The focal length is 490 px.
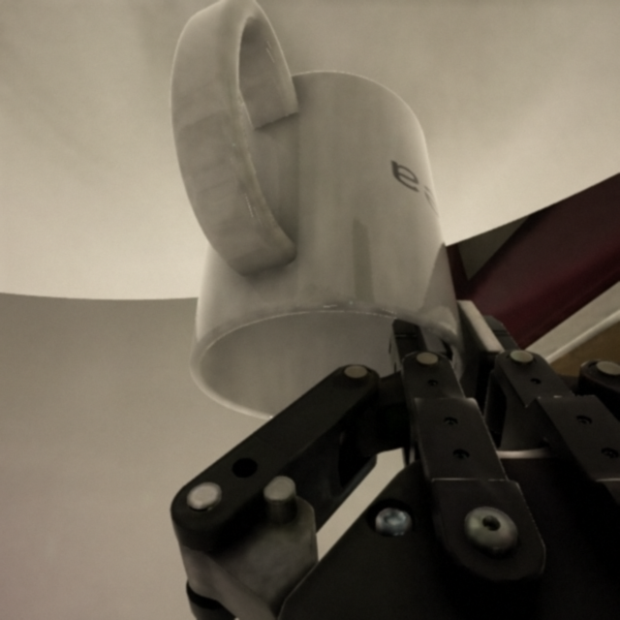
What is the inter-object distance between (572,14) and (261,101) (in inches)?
6.07

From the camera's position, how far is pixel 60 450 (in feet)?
1.854

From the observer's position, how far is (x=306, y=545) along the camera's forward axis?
8.2 cm

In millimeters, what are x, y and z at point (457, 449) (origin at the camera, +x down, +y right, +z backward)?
(24, 26, -86)

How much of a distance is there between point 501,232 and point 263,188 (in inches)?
35.00

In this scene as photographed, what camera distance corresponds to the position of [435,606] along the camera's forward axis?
6.7cm

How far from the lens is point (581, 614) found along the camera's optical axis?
65 millimetres

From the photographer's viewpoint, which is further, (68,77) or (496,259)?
(496,259)

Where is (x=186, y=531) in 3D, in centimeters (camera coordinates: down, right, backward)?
(3.6, -2.0, -7.9)

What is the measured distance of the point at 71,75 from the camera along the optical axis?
0.765 feet

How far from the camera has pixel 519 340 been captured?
0.574 meters

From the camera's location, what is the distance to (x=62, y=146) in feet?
0.884

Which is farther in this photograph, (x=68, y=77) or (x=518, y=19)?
(x=68, y=77)

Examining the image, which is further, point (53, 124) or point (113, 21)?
point (53, 124)

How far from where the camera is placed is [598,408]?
3.70 inches

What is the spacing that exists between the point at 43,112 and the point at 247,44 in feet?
0.523

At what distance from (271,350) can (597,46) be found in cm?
20.3
